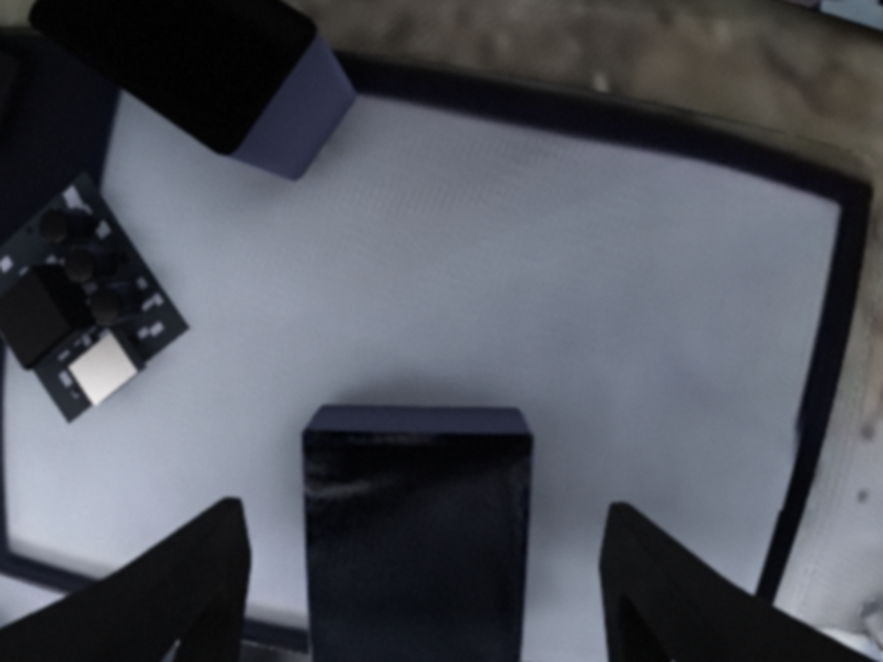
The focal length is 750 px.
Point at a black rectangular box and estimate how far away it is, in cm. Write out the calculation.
Location: (389, 580)
Edges: (305, 540), (528, 540)
Size in the image = 528 - 305 = 223 px
Physical size ≈ 4.1 cm
Depth = focal length * physical size / size in the image = 750 * 4.1 / 223 = 13.8 cm
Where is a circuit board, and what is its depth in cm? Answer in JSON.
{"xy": [75, 279], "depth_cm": 13.9}
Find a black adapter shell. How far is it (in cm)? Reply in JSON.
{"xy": [258, 117], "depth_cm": 9.9}
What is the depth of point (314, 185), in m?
0.150
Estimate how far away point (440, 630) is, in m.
0.135
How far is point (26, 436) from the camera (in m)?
0.156
